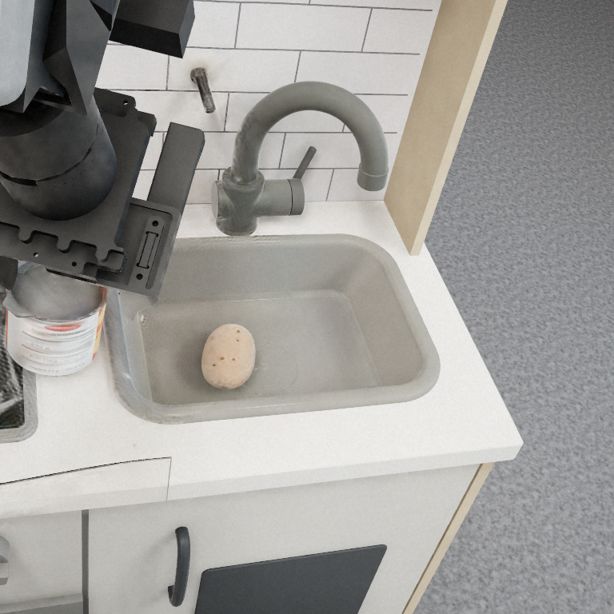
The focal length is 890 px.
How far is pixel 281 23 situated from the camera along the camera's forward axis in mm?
657

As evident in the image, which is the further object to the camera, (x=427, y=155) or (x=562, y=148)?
(x=562, y=148)

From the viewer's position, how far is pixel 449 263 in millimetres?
1781

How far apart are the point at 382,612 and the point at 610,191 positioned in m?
1.523

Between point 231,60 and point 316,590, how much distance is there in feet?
1.408

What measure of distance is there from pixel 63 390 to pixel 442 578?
0.835 metres

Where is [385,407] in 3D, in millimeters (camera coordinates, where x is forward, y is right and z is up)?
(635, 56, -72)

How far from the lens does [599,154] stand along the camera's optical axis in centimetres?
218.1

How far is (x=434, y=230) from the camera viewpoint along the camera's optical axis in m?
1.849

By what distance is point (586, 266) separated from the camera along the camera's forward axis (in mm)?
1851

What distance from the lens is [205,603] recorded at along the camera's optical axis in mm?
699

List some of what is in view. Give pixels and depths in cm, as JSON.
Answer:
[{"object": "can", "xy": [29, 334], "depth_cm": 57.3}, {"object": "brown potato", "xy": [226, 354], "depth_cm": 67.0}, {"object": "tap spout", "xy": [249, 136], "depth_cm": 67.2}]

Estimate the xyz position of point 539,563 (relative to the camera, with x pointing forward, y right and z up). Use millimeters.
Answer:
(1319, 345, -381)

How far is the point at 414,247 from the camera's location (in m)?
0.754

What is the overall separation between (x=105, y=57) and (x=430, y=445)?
362mm

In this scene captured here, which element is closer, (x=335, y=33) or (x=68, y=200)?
(x=68, y=200)

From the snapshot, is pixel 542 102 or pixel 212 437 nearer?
pixel 212 437

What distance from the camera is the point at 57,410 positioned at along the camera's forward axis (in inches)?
22.98
